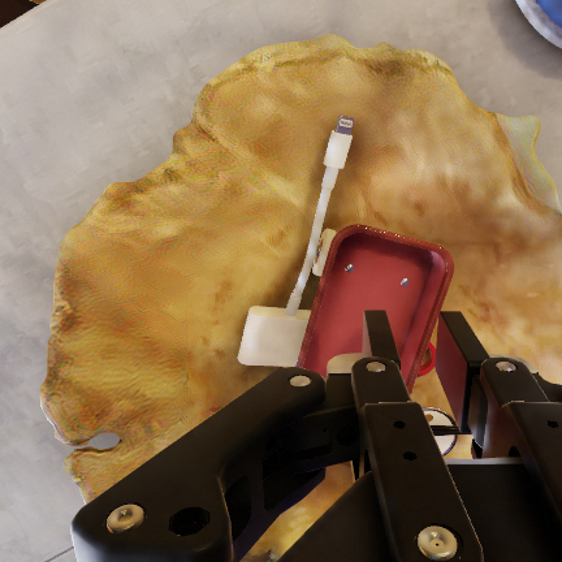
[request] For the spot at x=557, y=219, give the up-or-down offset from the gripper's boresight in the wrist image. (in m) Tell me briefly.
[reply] Jog 0.029 metres up.
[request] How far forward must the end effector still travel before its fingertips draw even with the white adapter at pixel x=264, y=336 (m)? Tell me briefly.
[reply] Roughly 0.056 metres ahead of the tips.
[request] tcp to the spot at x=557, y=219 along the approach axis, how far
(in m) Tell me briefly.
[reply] Still 0.048 metres.
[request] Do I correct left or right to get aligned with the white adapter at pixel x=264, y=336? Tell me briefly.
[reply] Hmm, left.
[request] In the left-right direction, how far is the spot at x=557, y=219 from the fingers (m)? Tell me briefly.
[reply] From here, 0.066 metres to the right.
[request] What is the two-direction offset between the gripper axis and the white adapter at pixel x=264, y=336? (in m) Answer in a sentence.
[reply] Move the gripper 0.055 metres to the left and 0.024 metres down.
